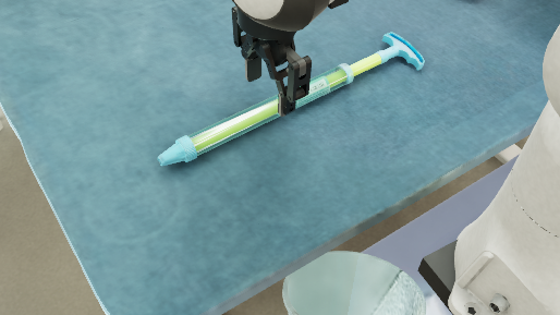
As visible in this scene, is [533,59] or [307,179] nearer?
[307,179]

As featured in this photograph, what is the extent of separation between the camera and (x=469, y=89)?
810 millimetres

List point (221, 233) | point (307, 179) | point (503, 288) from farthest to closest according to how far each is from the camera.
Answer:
point (307, 179) > point (221, 233) > point (503, 288)

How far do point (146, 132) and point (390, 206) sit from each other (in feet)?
1.088

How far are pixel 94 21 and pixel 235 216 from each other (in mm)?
448

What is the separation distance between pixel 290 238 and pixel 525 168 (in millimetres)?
274

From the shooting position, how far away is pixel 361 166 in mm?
716

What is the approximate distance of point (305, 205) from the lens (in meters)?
0.676

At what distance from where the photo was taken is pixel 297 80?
0.647 meters

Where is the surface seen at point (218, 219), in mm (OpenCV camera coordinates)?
(-72, 73, 661)

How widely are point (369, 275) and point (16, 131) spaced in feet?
1.849

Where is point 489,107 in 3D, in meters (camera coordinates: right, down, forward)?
(0.291, -0.070, 0.788)

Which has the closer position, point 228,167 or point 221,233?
point 221,233

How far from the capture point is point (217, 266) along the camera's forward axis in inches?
24.47

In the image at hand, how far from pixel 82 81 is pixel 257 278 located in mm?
408

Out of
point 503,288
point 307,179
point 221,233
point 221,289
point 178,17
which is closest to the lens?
point 503,288

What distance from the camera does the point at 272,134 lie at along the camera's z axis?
0.749 meters

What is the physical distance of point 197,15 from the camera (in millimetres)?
915

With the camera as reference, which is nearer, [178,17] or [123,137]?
[123,137]

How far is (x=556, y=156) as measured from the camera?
1.402 feet

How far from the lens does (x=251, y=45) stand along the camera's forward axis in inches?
26.84

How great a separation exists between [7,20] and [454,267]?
77.3cm

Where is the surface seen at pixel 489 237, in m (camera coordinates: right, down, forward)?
(0.194, 0.074, 0.526)
